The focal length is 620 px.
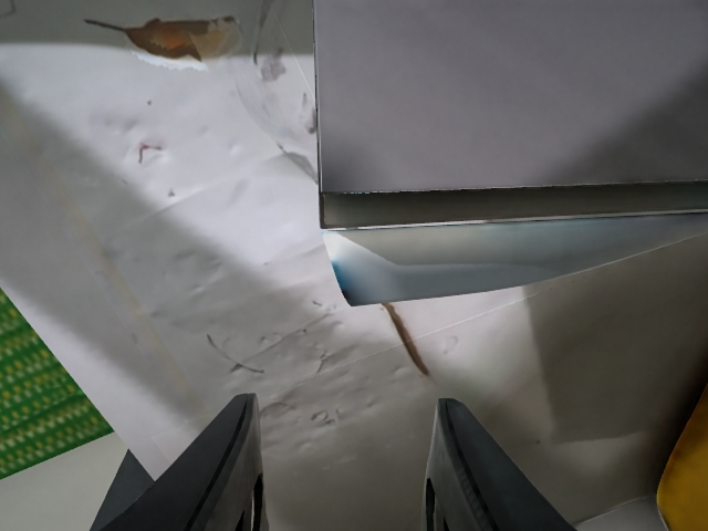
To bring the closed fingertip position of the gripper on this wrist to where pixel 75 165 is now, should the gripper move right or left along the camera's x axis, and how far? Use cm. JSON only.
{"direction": "left", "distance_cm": 10.2}

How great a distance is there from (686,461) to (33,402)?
3.440ft

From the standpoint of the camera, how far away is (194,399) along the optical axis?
0.277 meters

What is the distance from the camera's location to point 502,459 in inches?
3.11

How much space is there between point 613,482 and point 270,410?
166mm

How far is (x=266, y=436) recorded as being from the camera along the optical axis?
0.935 feet

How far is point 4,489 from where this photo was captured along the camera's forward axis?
3.507 ft

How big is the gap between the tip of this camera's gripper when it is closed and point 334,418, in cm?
18.6

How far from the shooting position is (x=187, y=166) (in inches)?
9.09

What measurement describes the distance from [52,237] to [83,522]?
0.794m

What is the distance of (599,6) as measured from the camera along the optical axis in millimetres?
90

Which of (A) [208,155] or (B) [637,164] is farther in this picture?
(A) [208,155]

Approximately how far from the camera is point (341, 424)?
11.11 inches

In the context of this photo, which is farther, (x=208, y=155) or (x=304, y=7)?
(x=208, y=155)

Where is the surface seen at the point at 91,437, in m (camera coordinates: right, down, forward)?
(-0.461, 0.302, 1.084)

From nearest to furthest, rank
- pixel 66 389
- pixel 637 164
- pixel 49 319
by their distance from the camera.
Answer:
1. pixel 637 164
2. pixel 49 319
3. pixel 66 389

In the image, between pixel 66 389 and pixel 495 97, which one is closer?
pixel 495 97

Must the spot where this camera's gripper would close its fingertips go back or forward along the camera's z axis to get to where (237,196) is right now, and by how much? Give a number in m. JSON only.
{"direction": "forward", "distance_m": 0.136}

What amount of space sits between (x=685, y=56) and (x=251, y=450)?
83 mm

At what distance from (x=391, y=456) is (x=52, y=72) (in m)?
0.213

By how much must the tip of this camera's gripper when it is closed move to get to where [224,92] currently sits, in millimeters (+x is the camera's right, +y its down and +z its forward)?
(-44, -88, 120)

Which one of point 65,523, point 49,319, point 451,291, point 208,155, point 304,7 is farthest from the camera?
point 65,523

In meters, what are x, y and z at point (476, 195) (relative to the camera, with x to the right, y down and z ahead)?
(0.020, -0.011, 0.100)

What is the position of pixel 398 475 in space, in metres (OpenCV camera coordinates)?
(0.021, 0.100, 0.295)

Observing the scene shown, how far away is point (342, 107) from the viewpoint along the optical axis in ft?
0.286

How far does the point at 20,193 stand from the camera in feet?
0.772

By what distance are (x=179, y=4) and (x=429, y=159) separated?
15.7 cm
